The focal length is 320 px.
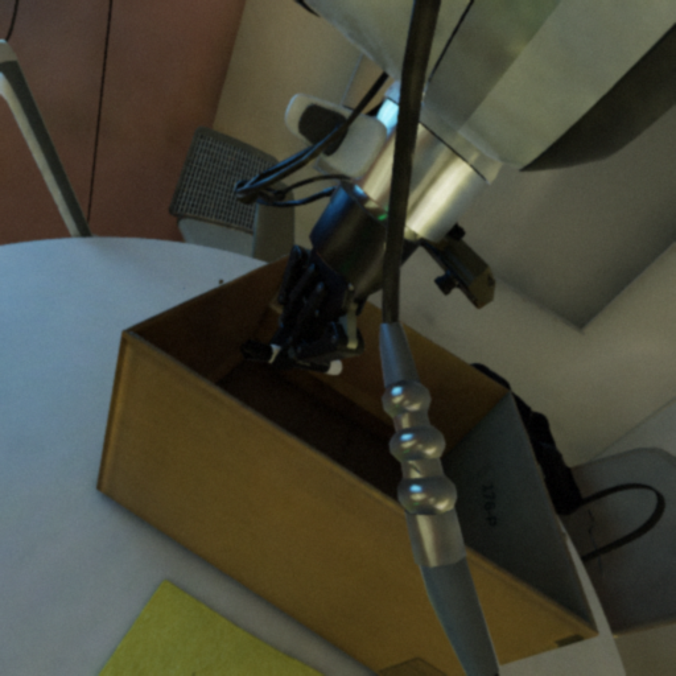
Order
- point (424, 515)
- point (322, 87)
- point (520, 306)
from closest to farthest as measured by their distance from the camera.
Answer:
point (424, 515), point (322, 87), point (520, 306)

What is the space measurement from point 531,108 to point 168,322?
1.017 ft

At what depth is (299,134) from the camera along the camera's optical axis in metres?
0.20

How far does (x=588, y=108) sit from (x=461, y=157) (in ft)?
0.31

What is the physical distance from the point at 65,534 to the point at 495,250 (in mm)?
2035

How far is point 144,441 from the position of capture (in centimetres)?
32.3

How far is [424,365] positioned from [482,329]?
166.6 centimetres

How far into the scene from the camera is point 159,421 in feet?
0.99

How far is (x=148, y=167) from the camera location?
1.75 meters

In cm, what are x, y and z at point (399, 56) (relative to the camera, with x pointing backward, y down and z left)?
(-11.3, -9.8, -2.1)

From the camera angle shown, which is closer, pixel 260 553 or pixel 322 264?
pixel 322 264

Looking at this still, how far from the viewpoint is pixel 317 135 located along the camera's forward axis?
201mm

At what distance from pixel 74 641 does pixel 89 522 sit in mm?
107

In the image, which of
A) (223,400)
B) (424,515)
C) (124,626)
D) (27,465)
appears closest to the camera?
(424,515)

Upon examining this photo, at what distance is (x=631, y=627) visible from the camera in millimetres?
707

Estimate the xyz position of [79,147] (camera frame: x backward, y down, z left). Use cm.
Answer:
(-139.8, -82.2, 111.2)

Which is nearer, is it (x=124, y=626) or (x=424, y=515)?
(x=424, y=515)

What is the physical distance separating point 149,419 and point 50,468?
0.21m

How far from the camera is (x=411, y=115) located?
0.252 ft

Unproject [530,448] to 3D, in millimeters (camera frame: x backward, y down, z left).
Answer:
(-444, 151, -263)

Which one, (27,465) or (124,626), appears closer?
(124,626)

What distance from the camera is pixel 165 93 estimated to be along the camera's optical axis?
5.231 ft

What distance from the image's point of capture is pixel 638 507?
0.87m
